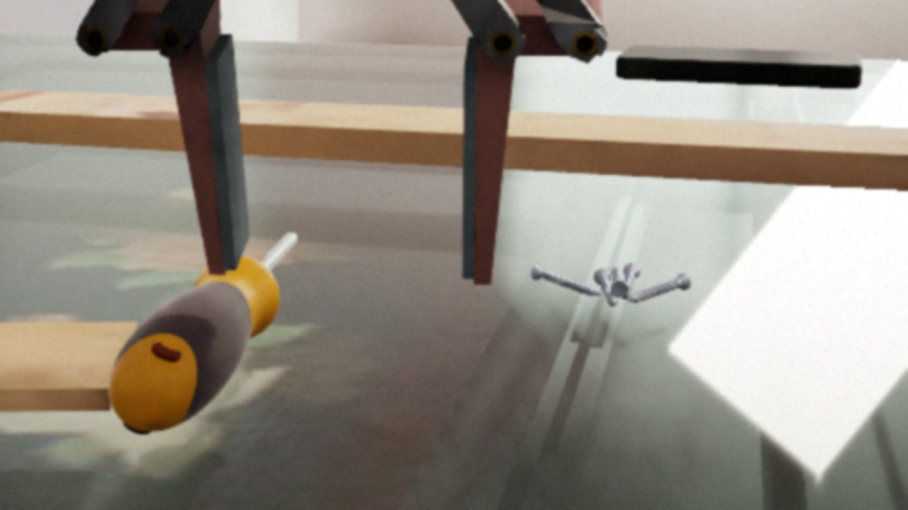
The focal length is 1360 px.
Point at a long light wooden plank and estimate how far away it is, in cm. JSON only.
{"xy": [737, 150], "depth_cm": 67.6}
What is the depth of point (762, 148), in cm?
67.2
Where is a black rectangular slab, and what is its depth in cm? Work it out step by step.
Pixel: (649, 62)
Edges: (616, 61), (862, 71)
Apparent size = sqrt((862 - 616)^2 + (71 - 61)^2) = 246 px
Physical size: about 17.3 cm
Distance from the camera = focal length * physical size / apparent size = 1360 * 17.3 / 246 = 95.6 cm
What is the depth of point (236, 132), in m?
0.354
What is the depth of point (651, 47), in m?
1.075
